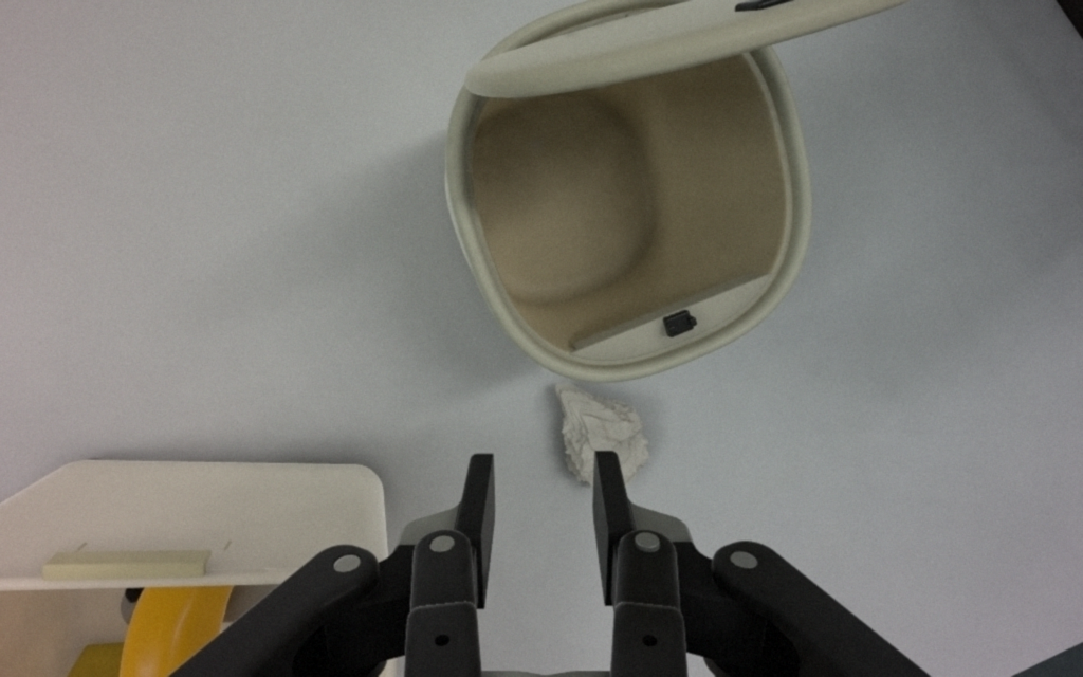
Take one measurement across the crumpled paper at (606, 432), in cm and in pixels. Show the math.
True span ≈ 4.7 cm
Edge pixels: (563, 439), (642, 427)
Span in pixels = √((642 - 563)² + (439 - 427)²) = 80 px
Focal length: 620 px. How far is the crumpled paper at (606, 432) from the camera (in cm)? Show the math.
Depth = focal length × true span / span in pixels = 620 × 4.7 / 80 = 36.4 cm
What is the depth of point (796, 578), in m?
0.12
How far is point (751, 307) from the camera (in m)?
0.25
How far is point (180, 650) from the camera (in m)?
0.27
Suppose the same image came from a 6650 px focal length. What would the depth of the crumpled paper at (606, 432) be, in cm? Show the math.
Depth = focal length × true span / span in pixels = 6650 × 4.7 / 80 = 390.7 cm
